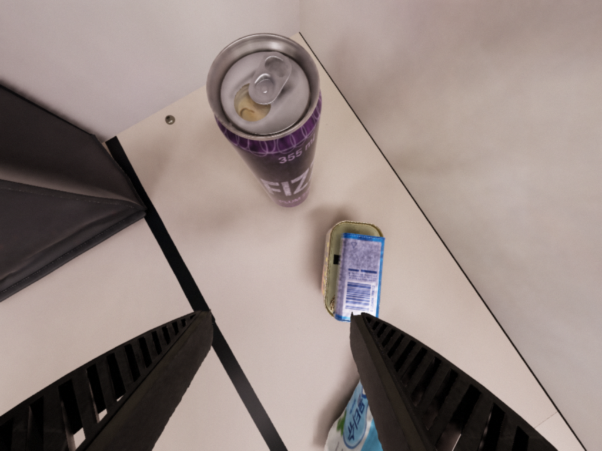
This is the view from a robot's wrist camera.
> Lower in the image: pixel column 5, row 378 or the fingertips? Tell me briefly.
In the image, pixel column 5, row 378 appears lower than the fingertips.
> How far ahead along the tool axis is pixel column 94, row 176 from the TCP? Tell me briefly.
About 5.0 inches along the axis.
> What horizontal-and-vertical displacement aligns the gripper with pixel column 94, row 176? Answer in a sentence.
Correction is 9.2 inches to the left and 3.8 inches up.
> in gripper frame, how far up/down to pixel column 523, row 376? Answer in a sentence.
For the arm to point straight at pixel column 523, row 376, its up/down shift in the gripper's frame is 5.7 inches down.
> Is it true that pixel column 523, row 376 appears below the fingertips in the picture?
Yes.
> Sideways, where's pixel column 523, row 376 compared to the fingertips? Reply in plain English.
11.1 inches to the right to line up with pixel column 523, row 376.
